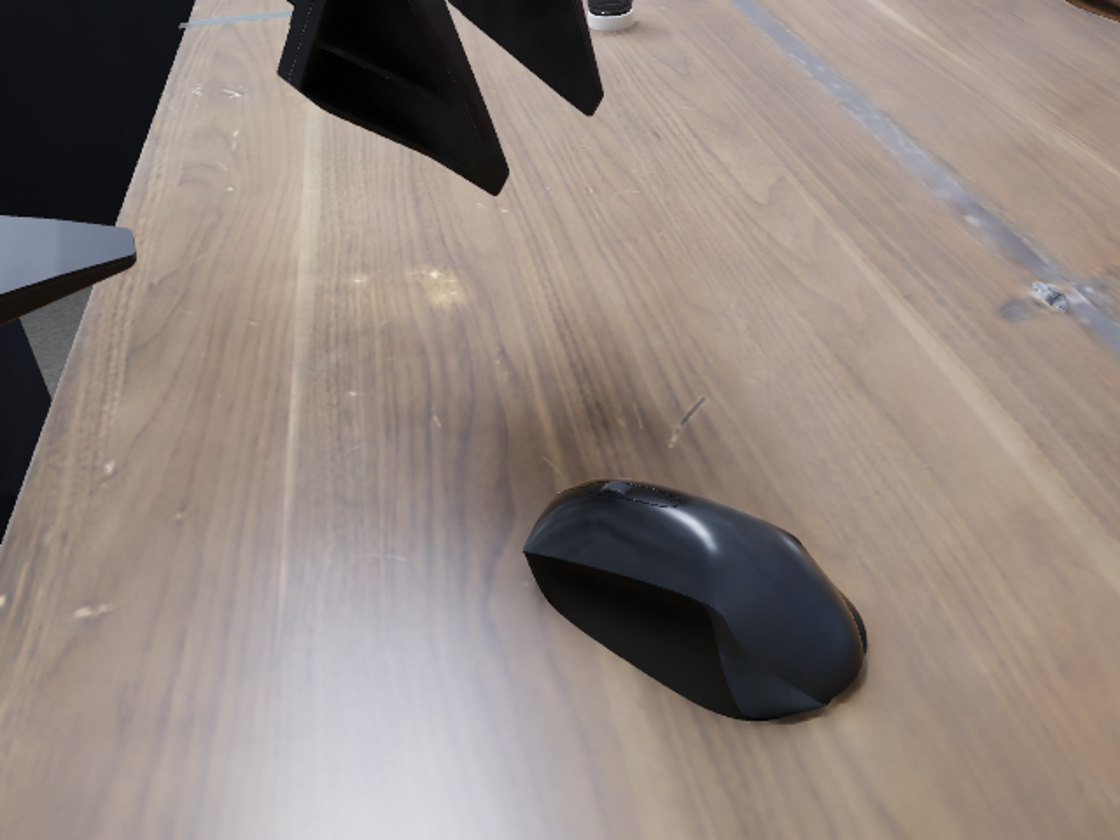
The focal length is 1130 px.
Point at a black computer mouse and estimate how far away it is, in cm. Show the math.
Pixel: (657, 609)
Endpoints: (549, 502), (850, 683)
Size in pixels = sqrt((850 - 549)**2 + (683 - 502)**2) = 351 px
Real size ~ 11.5 cm
Depth = focal length * real size / size in pixels = 1130 * 11.5 / 351 = 37.0 cm
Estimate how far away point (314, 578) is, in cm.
40.9
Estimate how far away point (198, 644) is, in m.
0.39
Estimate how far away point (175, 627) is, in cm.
39.3
